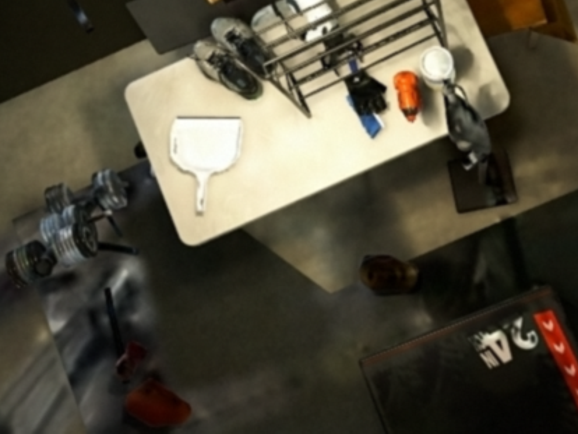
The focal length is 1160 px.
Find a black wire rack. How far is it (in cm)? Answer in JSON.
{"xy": [281, 62], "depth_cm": 375.2}
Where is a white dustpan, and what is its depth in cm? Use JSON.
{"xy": [218, 145], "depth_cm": 398.5}
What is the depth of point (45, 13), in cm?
505.9
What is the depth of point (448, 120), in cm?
358.8
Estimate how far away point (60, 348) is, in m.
4.81
